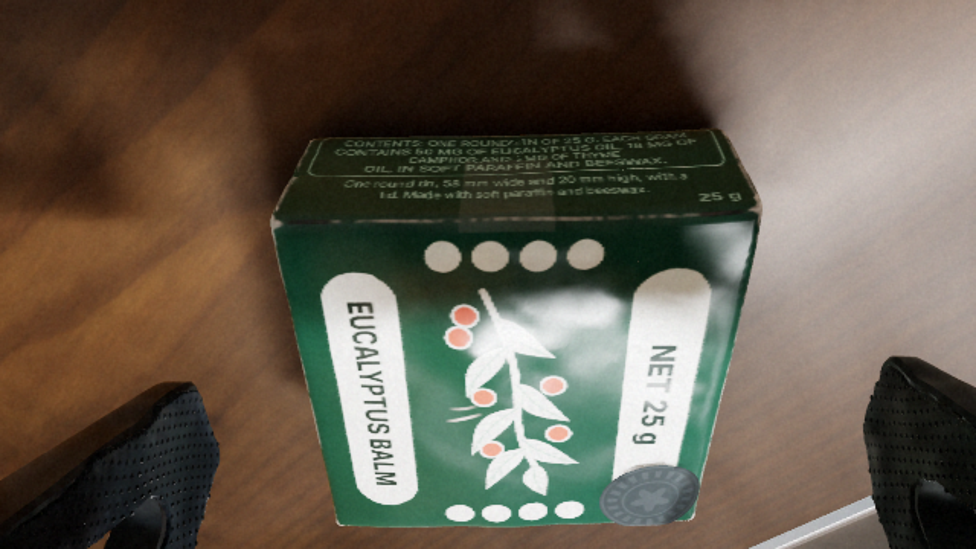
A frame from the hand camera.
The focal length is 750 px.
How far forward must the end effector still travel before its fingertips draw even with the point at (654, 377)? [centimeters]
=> 0.7 centimeters
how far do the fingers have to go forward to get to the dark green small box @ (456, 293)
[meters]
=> 0.007 meters
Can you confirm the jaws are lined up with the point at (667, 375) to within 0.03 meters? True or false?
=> true
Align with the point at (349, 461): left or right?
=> left
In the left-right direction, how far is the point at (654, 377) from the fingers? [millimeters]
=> right 18 millimeters
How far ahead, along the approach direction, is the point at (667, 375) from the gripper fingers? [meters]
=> 0.007 meters
